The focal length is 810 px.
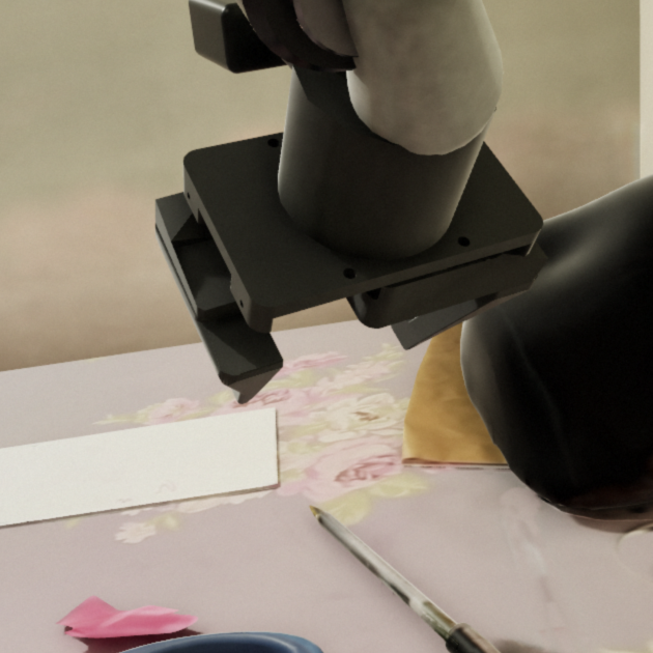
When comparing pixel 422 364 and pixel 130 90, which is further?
pixel 130 90

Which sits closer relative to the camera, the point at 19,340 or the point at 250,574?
the point at 250,574

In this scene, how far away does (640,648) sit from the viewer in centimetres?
30.5

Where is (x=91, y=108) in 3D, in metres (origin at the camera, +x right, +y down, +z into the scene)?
(-0.209, -0.194, 0.727)

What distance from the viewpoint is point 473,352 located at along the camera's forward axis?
0.489m

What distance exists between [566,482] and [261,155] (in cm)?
23.1

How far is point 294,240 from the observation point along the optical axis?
0.792ft

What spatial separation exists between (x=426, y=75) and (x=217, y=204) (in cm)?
9.5

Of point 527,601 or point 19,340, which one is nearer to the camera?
point 527,601

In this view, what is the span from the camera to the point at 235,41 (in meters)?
0.277

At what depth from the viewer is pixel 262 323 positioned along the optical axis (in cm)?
23.3

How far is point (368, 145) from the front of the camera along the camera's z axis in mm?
208

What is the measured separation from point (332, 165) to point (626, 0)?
0.620 meters

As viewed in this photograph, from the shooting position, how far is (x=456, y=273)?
261 mm

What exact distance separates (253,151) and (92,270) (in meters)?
0.550

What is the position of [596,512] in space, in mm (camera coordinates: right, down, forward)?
(132, 91, 393)

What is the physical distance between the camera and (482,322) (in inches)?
18.64
